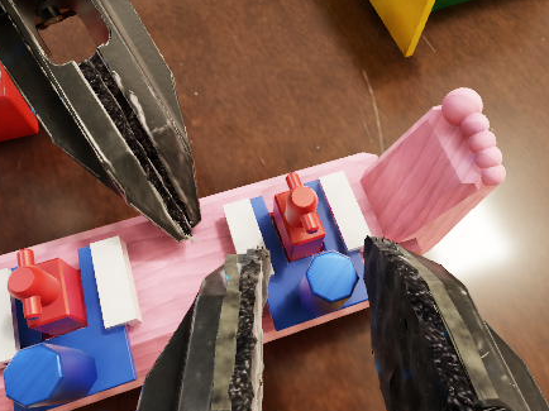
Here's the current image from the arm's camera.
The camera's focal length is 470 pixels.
Guess how far the surface at column 201, row 376 is from the lens. Use centimeters.
=> 7.3 centimetres
What is the depth value of the blue forked slider at column 49, row 381 (centimeters)?
=> 10.0 centimetres
So how far is the blue forked slider at column 49, row 381 from the red block at column 60, row 311 (centimeters)?
=> 2.1 centimetres
Please report how much more distance separates the camera from the surface at column 60, row 202 than from the red block at column 60, row 311. Use centimeters.
=> 7.0 centimetres
Is the surface at column 161, row 311 nearer the camera than the surface at column 497, row 103, or is it the reverse?
=> the surface at column 161, row 311
